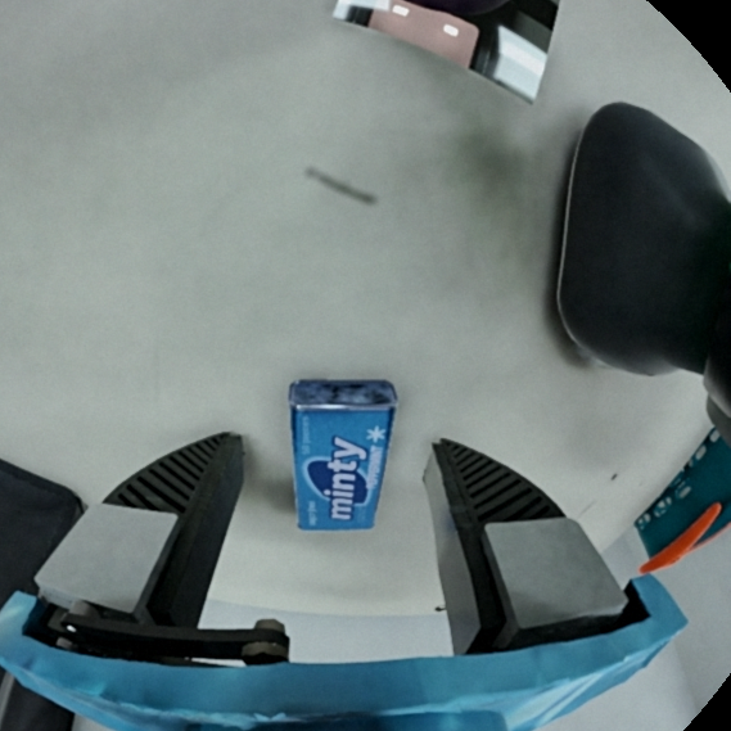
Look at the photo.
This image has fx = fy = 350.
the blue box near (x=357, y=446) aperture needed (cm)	4
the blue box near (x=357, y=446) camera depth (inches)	5
